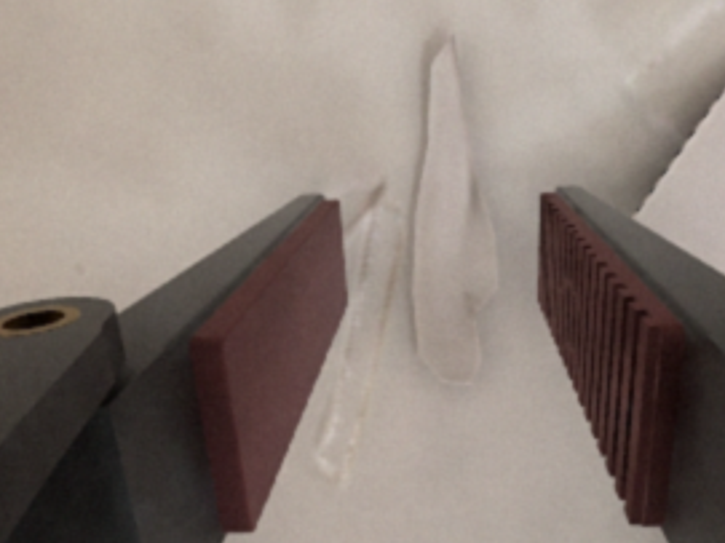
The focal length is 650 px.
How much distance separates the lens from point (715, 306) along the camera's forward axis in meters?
0.055

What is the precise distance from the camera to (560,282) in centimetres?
10.0

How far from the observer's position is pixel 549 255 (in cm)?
10.8

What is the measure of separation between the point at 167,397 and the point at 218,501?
1.5 centimetres

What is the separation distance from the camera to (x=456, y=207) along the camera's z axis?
150 millimetres

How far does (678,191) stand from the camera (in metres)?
0.132

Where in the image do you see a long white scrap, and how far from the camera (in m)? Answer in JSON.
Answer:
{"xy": [456, 201], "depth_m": 0.149}

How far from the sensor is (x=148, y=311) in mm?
64

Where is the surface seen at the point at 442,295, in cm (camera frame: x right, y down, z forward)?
(2.0, 0.7, 15.6)

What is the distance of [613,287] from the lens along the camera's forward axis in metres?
0.066

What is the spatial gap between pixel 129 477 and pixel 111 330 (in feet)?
0.035

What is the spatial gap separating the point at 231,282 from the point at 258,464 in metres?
0.020

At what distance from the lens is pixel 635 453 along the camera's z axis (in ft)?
0.191

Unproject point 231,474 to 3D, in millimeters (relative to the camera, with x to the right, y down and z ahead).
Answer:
(-12, 20, 62)
